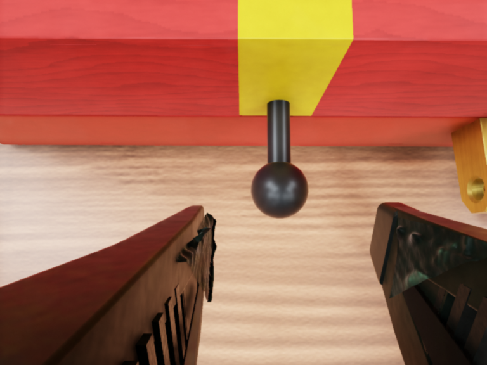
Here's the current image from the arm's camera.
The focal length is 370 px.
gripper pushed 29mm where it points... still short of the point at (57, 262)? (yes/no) yes
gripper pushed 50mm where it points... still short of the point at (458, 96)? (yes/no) no
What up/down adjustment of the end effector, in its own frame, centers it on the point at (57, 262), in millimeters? The gripper's vertical error to the point at (57, 262), expressed in its own frame, is 54mm down.
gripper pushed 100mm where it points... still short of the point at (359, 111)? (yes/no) no
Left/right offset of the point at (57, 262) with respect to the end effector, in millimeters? Roughly 90mm to the left.
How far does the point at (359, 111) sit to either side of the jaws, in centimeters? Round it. Roughly 3cm to the right for the point at (359, 111).
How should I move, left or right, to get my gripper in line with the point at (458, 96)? Confirmed: right.
